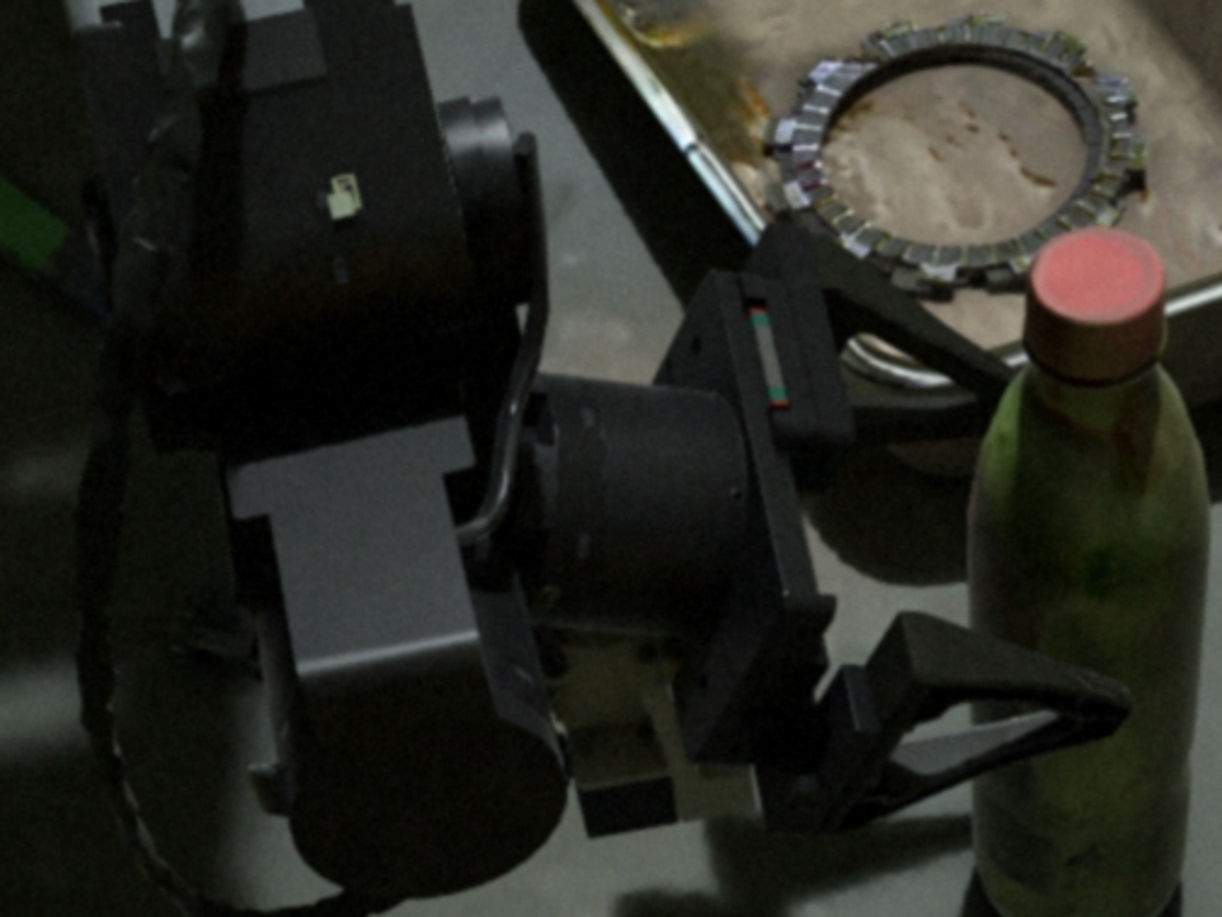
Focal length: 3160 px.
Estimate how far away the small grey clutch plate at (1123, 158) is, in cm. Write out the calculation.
Physical size ≈ 10.9 cm
Edge pixels: (795, 168), (1129, 130)
Apparent size = sqrt((1129 - 795)^2 + (168 - 130)^2) = 336 px
Distance = focal length * physical size / apparent size = 3160 * 10.9 / 336 = 102.5 cm
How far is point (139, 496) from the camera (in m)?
0.985
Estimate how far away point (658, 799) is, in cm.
80.1
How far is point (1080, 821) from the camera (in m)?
0.810
